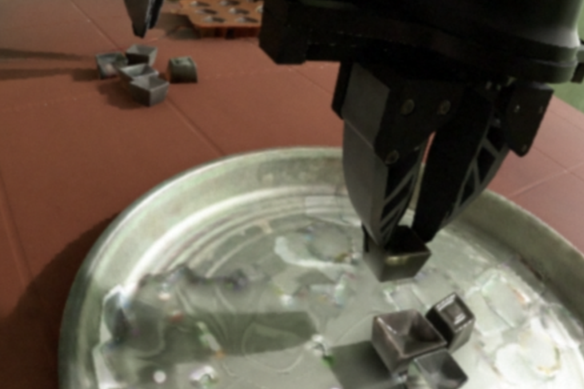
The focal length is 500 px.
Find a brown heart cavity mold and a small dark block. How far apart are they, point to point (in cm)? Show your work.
Brown heart cavity mold: pixel (215, 16), depth ~ 53.7 cm
Small dark block: pixel (410, 249), depth ~ 21.5 cm
Offset across the image ~ 27.3 cm
Depth offset = 53.7 - 21.5 = 32.2 cm
Straight-line distance = sqrt(offset across the image**2 + depth offset**2) = sqrt(27.3**2 + 32.2**2) = 42.2 cm
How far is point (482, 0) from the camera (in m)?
0.12
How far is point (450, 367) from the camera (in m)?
0.20
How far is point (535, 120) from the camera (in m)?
0.18
